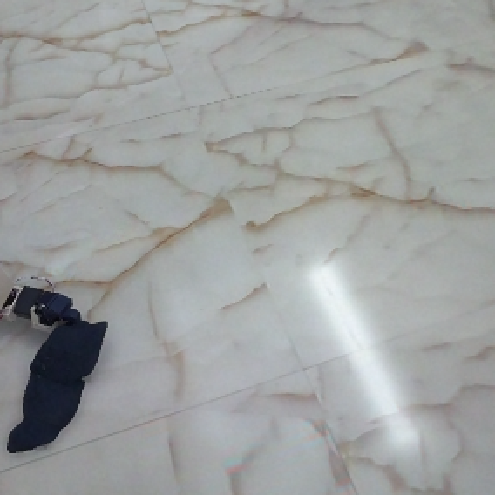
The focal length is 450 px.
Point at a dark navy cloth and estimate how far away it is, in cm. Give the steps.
Position in the image: (56, 398)
Edge pixels: (29, 375), (81, 396)
Span in pixels = √((81 - 29)² + (396 - 375)²) = 56 px
Real span ≈ 8.4 cm
Depth = focal length · real span / span in pixels = 450 · 8.4 / 56 = 67.5 cm
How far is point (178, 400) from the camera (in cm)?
67.1
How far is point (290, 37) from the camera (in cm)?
109.9
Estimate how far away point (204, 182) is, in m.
0.877
